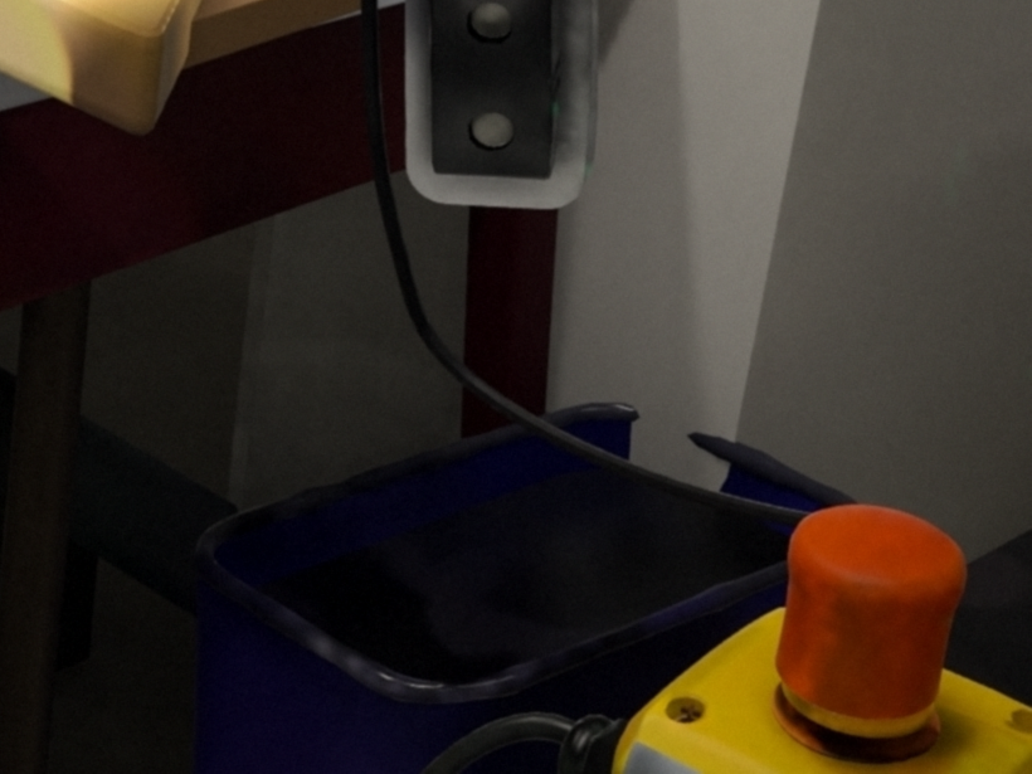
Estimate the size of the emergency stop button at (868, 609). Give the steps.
Real size ≈ 4.5 cm
Edges: (847, 716), (888, 508)
Apparent size = √((888 − 847)² + (716 − 508)²) = 212 px
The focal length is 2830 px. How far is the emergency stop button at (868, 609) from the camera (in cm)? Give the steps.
Distance = focal length × real size ÷ apparent size = 2830 × 4.5 ÷ 212 = 60.1 cm
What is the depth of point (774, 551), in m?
1.85
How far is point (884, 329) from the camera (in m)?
2.01
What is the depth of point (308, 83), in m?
1.64
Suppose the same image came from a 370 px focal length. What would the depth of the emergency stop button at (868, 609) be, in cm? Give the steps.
Distance = focal length × real size ÷ apparent size = 370 × 4.5 ÷ 212 = 7.9 cm
